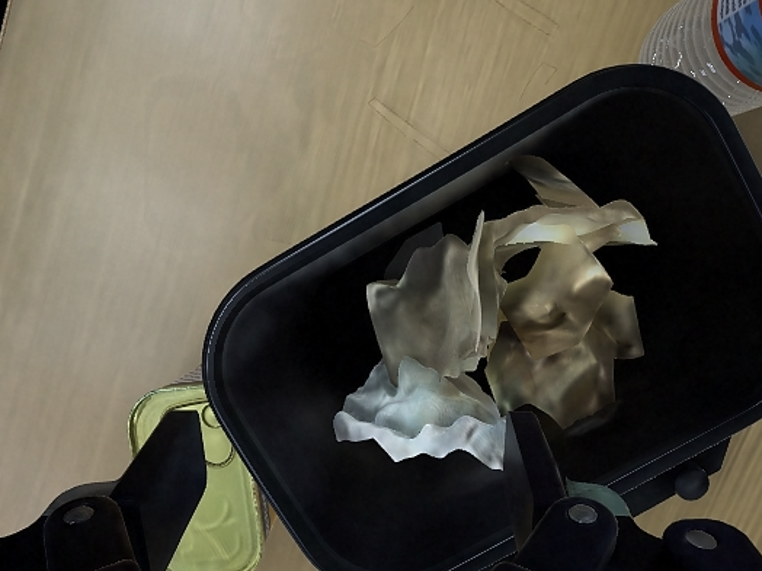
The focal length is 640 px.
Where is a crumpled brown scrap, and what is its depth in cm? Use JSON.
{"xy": [415, 297], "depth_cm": 23.8}
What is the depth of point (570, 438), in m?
0.260
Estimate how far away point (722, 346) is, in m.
0.249
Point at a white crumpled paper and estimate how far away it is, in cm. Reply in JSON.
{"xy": [451, 411], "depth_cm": 24.9}
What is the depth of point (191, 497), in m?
0.147
